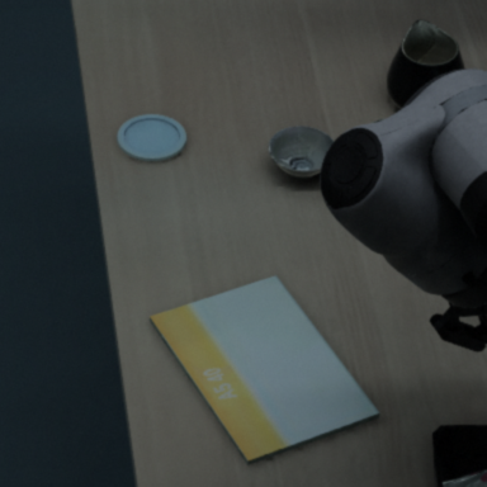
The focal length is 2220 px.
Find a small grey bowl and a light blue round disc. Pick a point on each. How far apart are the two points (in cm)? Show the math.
Small grey bowl: at (289, 154), depth ≈ 242.2 cm
Light blue round disc: at (135, 133), depth ≈ 245.5 cm
Offset across the image ≈ 17.0 cm
Depth offset = 245.5 - 242.2 = 3.3 cm
Distance = sqrt(offset across the image^2 + depth offset^2) = sqrt(17.0^2 + 3.3^2) = 17.3 cm
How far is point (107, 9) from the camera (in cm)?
262.7
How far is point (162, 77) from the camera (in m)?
2.534
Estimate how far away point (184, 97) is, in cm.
250.9
